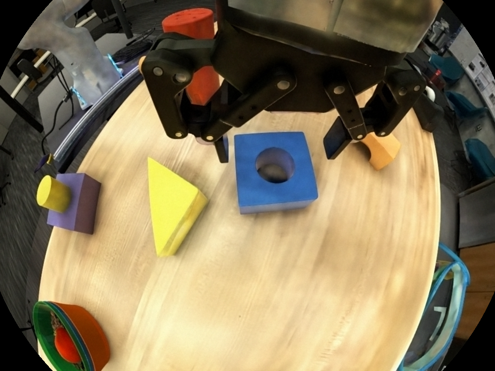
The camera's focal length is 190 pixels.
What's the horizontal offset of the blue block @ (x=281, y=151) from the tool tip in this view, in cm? Right: 0.7 centimetres.
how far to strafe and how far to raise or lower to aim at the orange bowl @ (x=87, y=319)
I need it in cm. Left: 22.8 centimetres / down: 19.7 centimetres.
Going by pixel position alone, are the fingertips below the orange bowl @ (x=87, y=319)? No.
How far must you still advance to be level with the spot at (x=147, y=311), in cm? 4.2 centimetres.
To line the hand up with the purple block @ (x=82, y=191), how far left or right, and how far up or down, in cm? Left: 23.3 centimetres / down: 3.1 centimetres.
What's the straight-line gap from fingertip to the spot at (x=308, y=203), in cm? 5.6 centimetres.
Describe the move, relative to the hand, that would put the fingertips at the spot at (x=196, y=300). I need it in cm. Left: 8.0 centimetres / down: 14.0 centimetres / forward: 4.3 centimetres.
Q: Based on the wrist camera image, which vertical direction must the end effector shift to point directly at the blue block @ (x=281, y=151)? Up.
